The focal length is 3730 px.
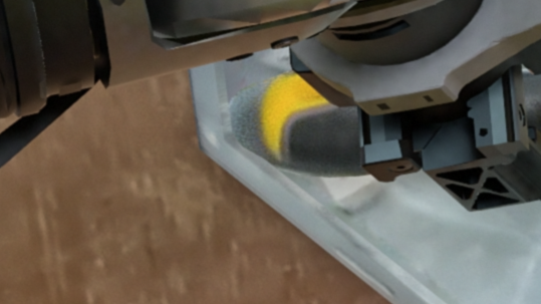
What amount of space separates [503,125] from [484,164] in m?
0.02

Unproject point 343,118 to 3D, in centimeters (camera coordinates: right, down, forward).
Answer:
(1.9, -0.9, 97.1)

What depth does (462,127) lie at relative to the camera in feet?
2.92

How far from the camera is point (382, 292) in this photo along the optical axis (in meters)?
0.97

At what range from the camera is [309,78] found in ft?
2.91

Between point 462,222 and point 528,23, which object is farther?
point 462,222

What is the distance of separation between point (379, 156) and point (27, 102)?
157mm

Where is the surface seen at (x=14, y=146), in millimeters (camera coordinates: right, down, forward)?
(-53, -1, 767)

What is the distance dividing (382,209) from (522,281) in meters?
0.04

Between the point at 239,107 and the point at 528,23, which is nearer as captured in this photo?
the point at 528,23

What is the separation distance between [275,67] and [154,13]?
25.9 centimetres

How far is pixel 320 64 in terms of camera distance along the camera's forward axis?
86.6 centimetres

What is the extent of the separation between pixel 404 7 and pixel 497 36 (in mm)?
34

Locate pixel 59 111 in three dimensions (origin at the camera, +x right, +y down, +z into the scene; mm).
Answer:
(-43, -8, 769)

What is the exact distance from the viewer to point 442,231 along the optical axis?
98.1cm

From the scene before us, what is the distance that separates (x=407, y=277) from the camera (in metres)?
0.96

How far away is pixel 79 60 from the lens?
74.1 cm

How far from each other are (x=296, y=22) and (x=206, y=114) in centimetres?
23.9

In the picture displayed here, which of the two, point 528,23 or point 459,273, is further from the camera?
point 459,273

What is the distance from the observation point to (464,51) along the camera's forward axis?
85.5 centimetres

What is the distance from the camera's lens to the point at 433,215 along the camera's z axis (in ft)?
3.23
